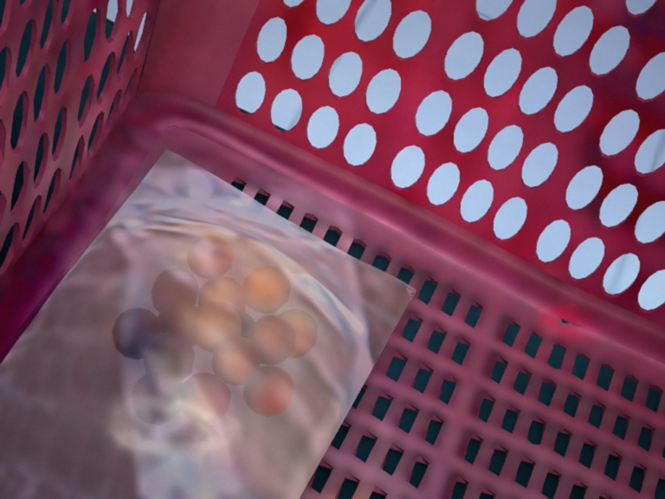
The distance between the lens and the large magenta basket at (304, 178) is sixty-seven centimetres.
The spot at (459, 89) appears at a camera distance of sixty-five centimetres.
The distance from the camera to the spot at (571, 488) is sixty-one centimetres.
From where the picture was taken, the spot at (144, 47) is about sixty-three centimetres away.
The camera is separated from the spot at (558, 190) by sixty-six centimetres.
